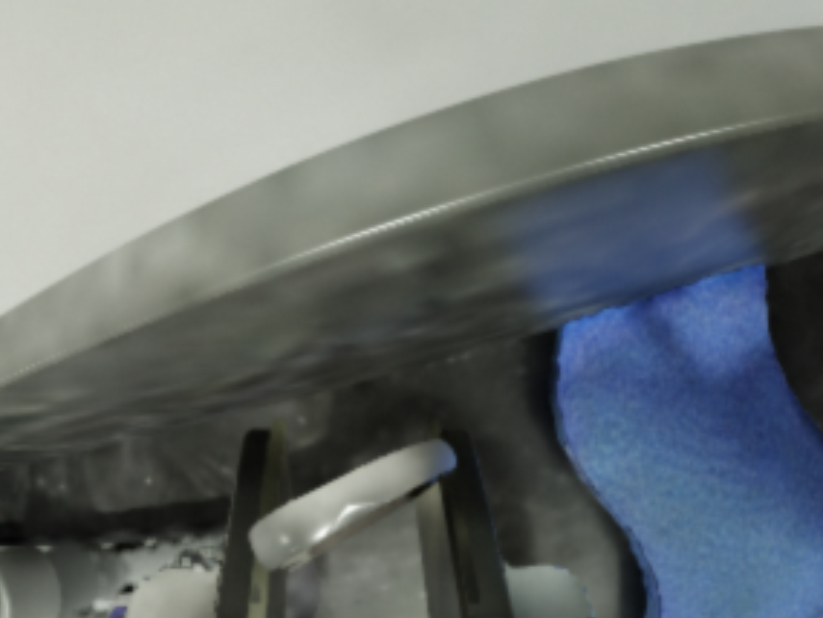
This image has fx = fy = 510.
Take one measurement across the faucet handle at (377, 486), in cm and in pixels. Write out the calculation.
True size ≈ 2.6 cm
Edge pixels: (257, 555), (449, 445)
Apparent size = sqrt((449 - 257)^2 + (555 - 445)^2) = 221 px
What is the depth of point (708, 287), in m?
0.113
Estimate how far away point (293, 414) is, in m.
0.176
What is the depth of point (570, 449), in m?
0.125
